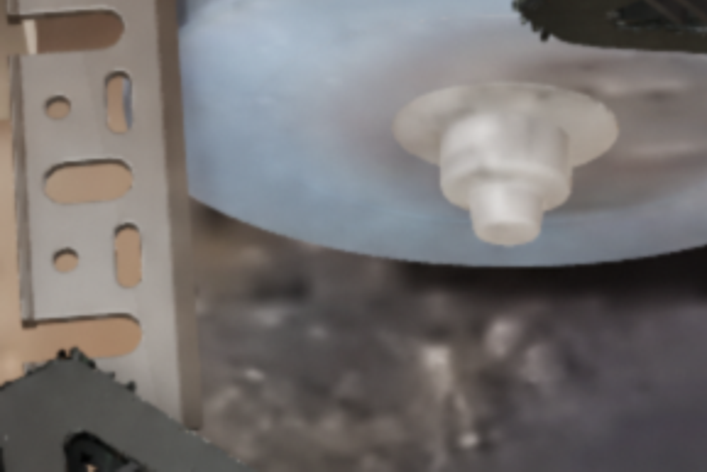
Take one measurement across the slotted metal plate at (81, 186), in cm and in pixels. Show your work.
Physical size ~ 2.9 cm
Edge pixels: (14, 191), (188, 180)
Apparent size = sqrt((188 - 14)**2 + (191 - 180)**2) = 174 px
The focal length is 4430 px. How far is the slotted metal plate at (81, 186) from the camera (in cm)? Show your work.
Depth = focal length * physical size / apparent size = 4430 * 2.9 / 174 = 73.8 cm
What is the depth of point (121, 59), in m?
0.767
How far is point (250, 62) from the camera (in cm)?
78.8
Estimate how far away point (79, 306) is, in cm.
74.8
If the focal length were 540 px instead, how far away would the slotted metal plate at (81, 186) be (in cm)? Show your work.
Depth = focal length * physical size / apparent size = 540 * 2.9 / 174 = 9.0 cm
